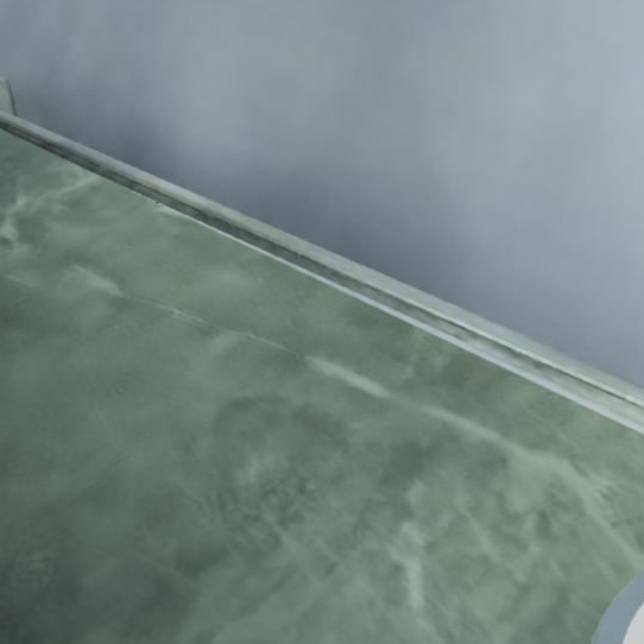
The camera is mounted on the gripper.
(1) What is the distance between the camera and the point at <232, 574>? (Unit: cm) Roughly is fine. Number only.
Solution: 20
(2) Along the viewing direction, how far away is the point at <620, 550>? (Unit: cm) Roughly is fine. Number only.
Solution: 21
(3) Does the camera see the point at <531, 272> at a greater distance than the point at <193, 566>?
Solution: Yes.
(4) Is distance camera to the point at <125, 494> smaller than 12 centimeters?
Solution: No.
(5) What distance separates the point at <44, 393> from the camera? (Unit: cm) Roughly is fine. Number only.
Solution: 26
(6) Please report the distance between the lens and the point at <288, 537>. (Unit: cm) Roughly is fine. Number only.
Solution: 21
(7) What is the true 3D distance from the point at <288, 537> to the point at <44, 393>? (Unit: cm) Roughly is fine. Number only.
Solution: 10
